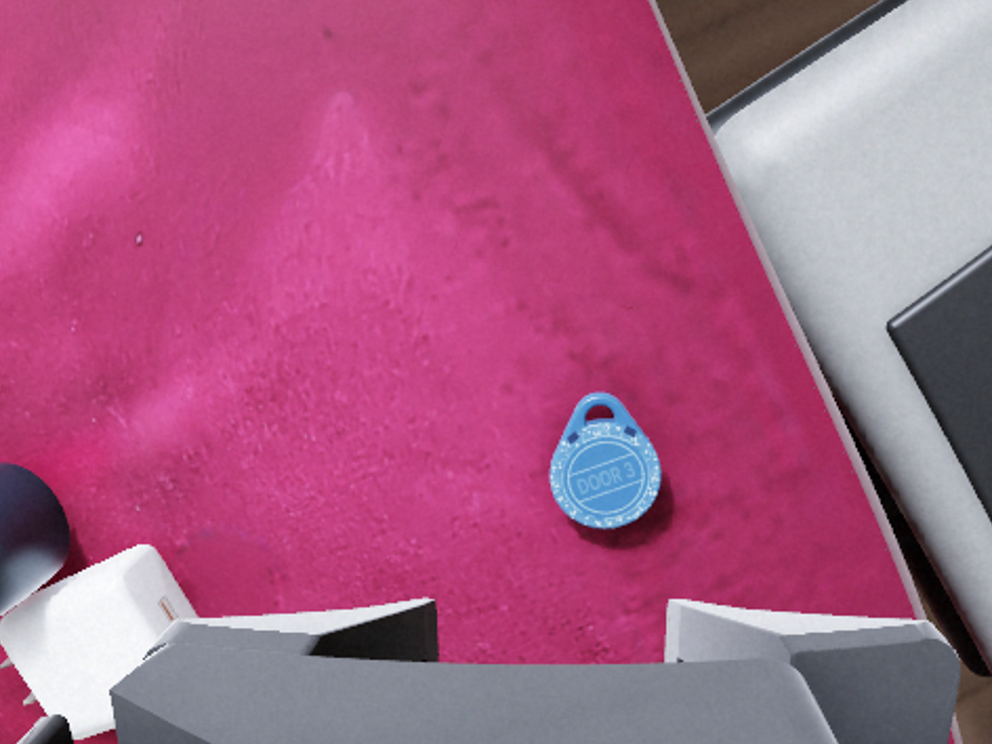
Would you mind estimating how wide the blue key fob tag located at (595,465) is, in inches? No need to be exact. 1 in
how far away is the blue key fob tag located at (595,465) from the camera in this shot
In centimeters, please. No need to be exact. 22 cm
